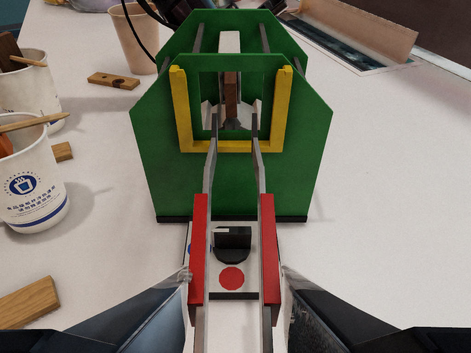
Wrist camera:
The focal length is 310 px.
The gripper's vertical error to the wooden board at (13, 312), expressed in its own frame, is 7.0 cm down.
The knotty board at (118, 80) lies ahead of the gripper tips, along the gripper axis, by 38.8 cm.
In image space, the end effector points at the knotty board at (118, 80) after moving up.
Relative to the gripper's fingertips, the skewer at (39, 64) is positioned 20.5 cm left, 12.3 cm up and 23.1 cm forward.
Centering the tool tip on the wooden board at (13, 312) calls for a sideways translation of 15.4 cm left.
